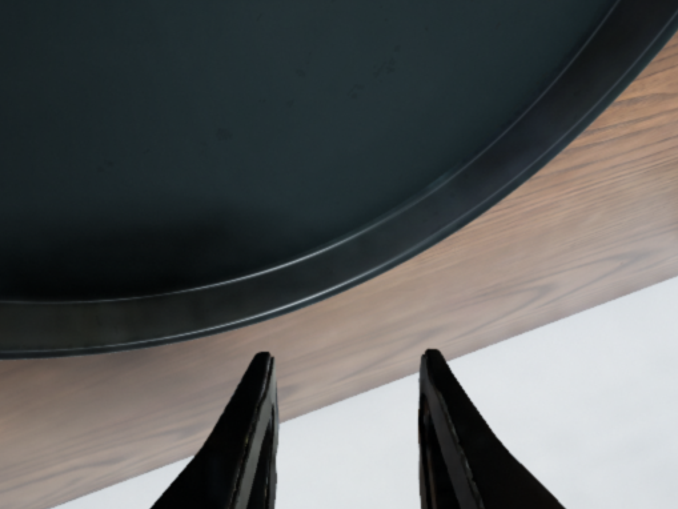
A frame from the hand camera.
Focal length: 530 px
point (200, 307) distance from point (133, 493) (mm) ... 352
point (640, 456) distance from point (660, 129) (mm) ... 336
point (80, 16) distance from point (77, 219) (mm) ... 86
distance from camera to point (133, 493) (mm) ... 522
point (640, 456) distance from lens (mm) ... 499
